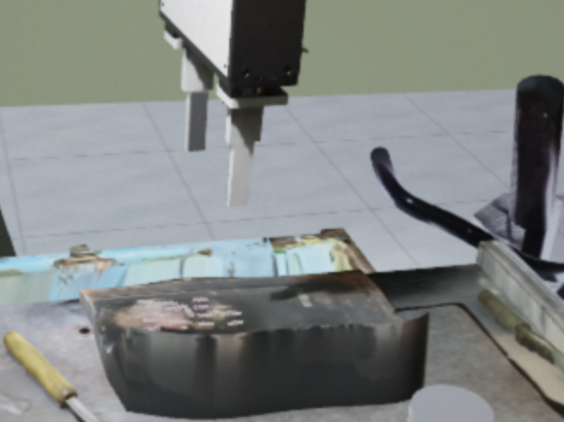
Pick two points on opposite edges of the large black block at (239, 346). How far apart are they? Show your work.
Physical size ≈ 20.8 cm
Edge pixels: (100, 353), (429, 337)
Size in pixels = √((429 - 100)² + (353 - 337)²) = 329 px
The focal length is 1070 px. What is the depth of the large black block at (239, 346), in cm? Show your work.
Depth = focal length × physical size / size in pixels = 1070 × 20.8 / 329 = 67.6 cm
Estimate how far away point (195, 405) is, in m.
0.651
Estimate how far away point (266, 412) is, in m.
0.663
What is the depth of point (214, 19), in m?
0.640
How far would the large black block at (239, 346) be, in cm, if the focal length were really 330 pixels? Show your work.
Depth = focal length × physical size / size in pixels = 330 × 20.8 / 329 = 20.9 cm
